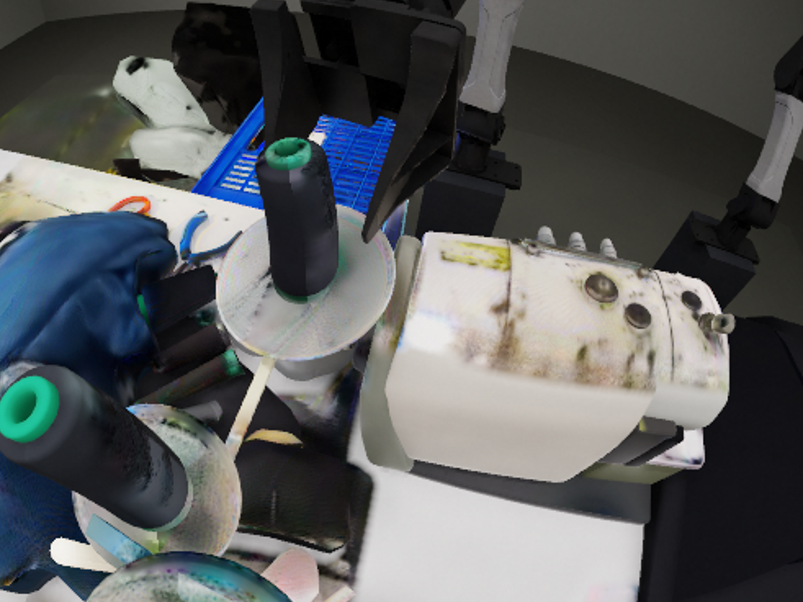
farther target (the black thread cone @ column 300, row 198, the white overlock sewing machine @ column 497, row 388):
the white overlock sewing machine
width of the black thread cone @ column 300, row 198 in scene:
4 centimetres
